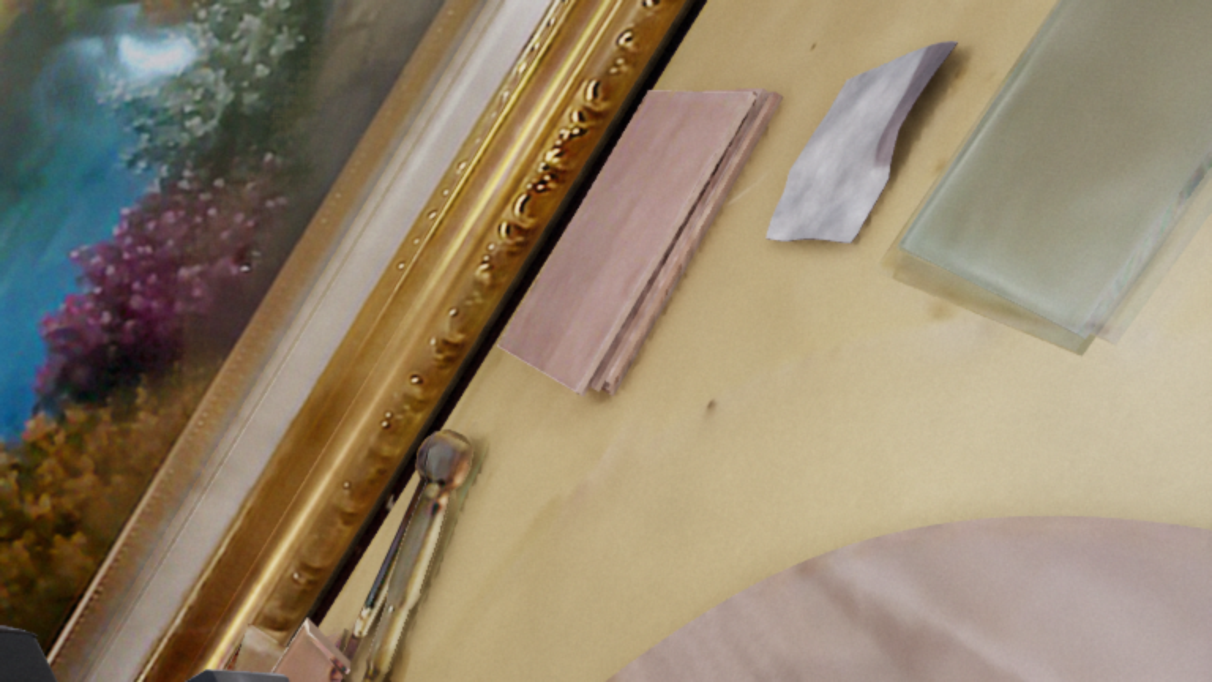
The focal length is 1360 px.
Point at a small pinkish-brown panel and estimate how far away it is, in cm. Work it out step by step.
Position in the image: (568, 297)
Edge pixels: (539, 370), (703, 91)
Apparent size = √((703 - 539)² + (370 - 91)²) = 324 px
Physical size ≈ 17.6 cm
Distance from the camera = focal length · physical size / apparent size = 1360 · 17.6 / 324 = 73.9 cm
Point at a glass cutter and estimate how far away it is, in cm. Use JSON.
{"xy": [439, 488], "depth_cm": 76.5}
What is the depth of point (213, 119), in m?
0.813
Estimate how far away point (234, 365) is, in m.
0.849
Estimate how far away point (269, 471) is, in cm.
85.9
